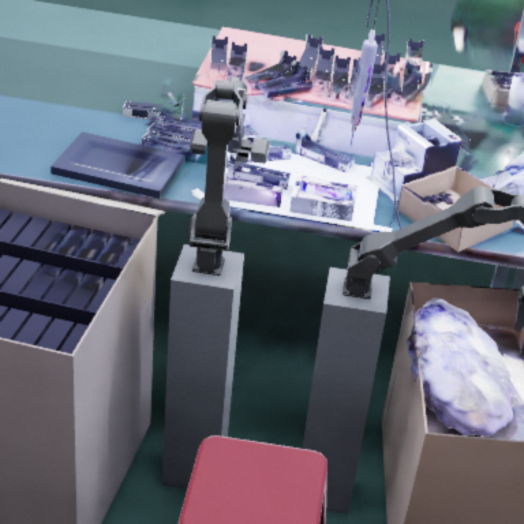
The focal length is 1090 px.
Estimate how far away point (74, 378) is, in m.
2.19
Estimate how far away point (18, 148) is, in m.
2.75
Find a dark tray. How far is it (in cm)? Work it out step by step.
Position in the image: (97, 157)
Opposite edges: (64, 152), (174, 177)
Apparent size = sqrt((174 - 64)^2 + (177 - 152)^2) = 113 px
Real size ≈ 28.5 cm
Depth = focal length * real size / apparent size = 1090 * 28.5 / 113 = 274.9 cm
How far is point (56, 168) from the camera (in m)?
2.66
